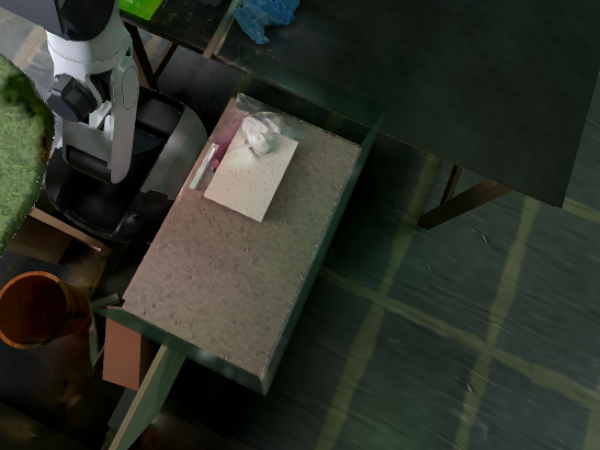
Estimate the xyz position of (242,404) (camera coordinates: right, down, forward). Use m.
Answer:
(-0.275, 0.845, 1.774)

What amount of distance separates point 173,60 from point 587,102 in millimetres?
1929

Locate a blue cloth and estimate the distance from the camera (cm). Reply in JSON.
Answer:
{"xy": [276, 2], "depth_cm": 131.9}

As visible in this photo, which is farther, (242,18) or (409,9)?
(409,9)

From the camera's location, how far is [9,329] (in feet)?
4.733

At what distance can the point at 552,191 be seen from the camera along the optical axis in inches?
52.38

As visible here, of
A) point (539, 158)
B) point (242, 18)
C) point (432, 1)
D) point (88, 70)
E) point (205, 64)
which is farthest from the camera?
point (205, 64)

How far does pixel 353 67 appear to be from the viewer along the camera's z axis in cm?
133.7

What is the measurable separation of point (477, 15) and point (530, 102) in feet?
1.223

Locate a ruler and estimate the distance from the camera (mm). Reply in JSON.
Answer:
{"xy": [217, 36], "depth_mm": 1285}

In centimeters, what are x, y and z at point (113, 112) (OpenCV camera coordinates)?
(-64.7, -38.8, 124.5)

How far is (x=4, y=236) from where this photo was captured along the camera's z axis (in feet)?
3.541

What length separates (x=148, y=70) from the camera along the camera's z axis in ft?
5.804

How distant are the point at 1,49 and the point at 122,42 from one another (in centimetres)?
154.5

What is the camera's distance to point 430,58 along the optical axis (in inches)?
54.70

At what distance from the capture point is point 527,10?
1498mm

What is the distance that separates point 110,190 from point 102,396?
0.963 metres

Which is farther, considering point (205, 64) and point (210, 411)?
point (205, 64)

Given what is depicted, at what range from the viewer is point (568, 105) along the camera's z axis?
142.0 cm
